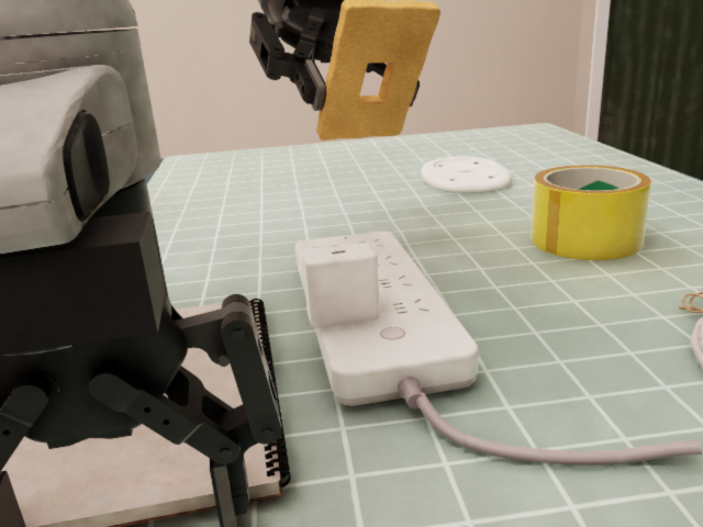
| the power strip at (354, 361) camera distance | 356 millimetres |
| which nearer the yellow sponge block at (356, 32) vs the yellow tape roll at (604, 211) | The yellow sponge block |
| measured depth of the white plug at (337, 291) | 387 millimetres |
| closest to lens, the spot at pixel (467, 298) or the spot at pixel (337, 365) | The spot at pixel (337, 365) |
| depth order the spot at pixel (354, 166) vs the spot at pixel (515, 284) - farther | The spot at pixel (354, 166) |
